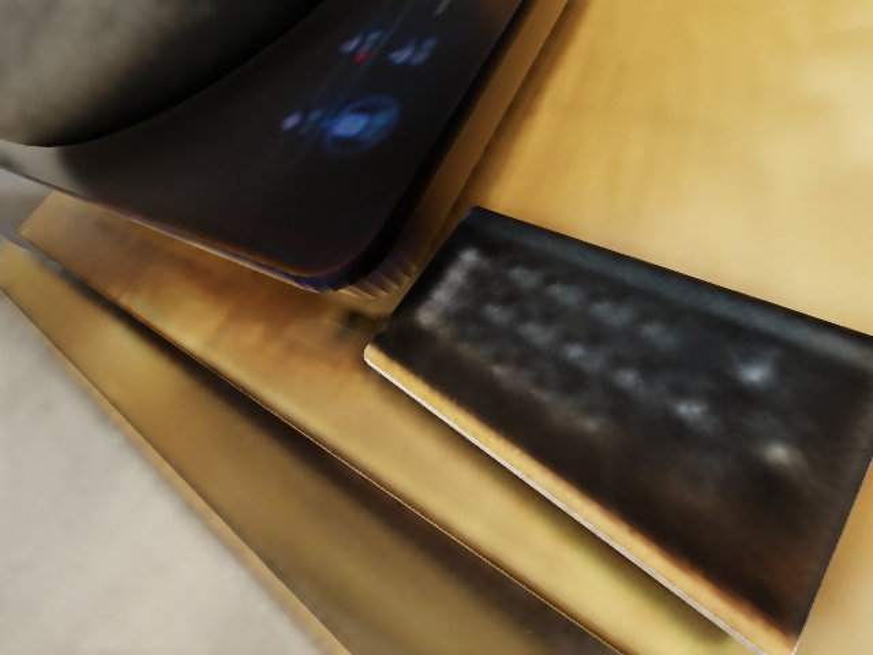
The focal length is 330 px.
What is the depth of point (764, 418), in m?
0.059
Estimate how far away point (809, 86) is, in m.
0.102
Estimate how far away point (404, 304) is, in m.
0.094
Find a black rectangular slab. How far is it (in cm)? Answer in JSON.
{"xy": [719, 444], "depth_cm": 6.0}
